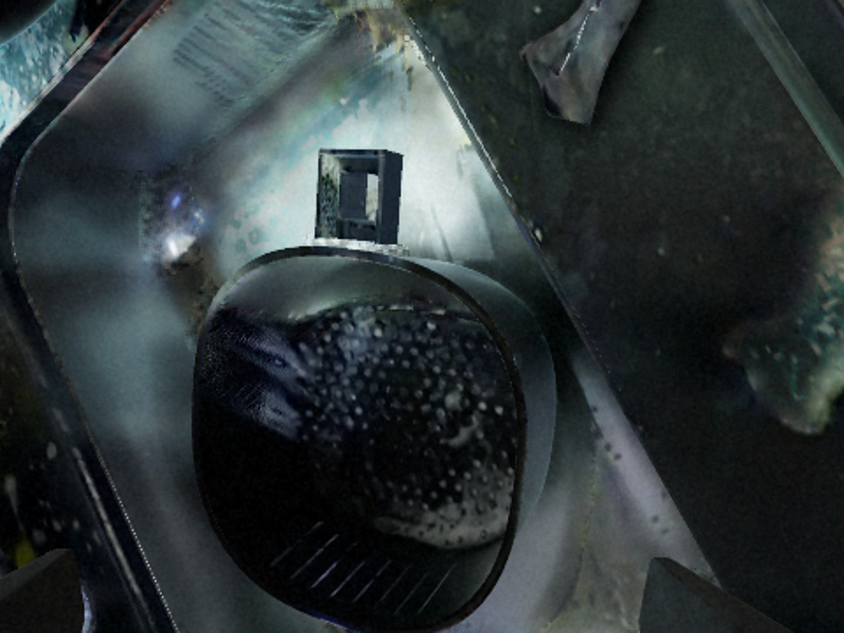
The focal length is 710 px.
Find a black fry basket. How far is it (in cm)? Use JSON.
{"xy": [329, 473], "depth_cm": 52.6}
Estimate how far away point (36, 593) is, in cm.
9.7
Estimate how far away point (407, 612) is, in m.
0.409
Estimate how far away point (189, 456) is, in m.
0.504
